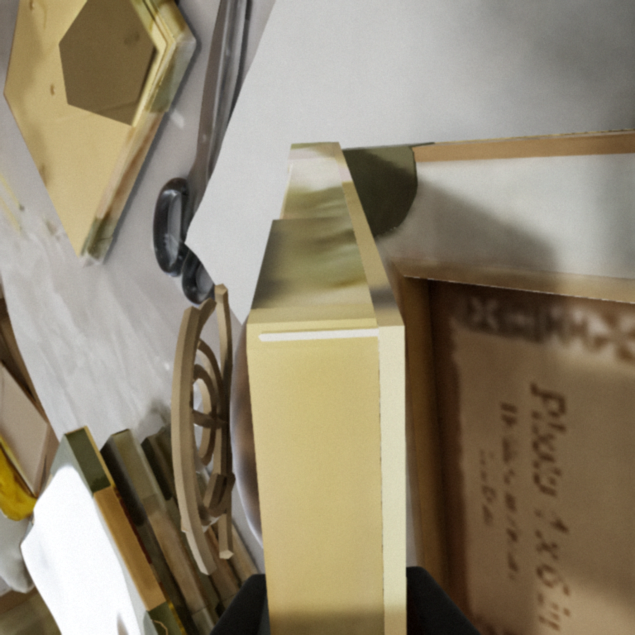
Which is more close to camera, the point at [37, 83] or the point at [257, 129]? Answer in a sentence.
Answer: Between the point at [257, 129] and the point at [37, 83], the nearer to the camera turns out to be the point at [257, 129].
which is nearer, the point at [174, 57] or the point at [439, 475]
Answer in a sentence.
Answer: When the point at [174, 57] and the point at [439, 475] are compared by distance to the camera, the closer is the point at [439, 475].
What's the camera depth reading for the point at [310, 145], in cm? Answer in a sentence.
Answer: The range from the camera to the point at [310, 145] is 22.6 centimetres.
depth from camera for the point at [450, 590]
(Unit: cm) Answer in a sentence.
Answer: The distance between the lens and the point at [450, 590] is 28.5 centimetres.
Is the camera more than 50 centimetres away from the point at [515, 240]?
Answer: nope
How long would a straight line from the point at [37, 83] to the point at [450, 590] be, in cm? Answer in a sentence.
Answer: As the crow flies, the point at [37, 83] to the point at [450, 590] is 46.9 centimetres.
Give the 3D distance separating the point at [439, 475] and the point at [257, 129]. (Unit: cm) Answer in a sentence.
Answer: The distance from the point at [439, 475] to the point at [257, 129] is 18.8 centimetres.
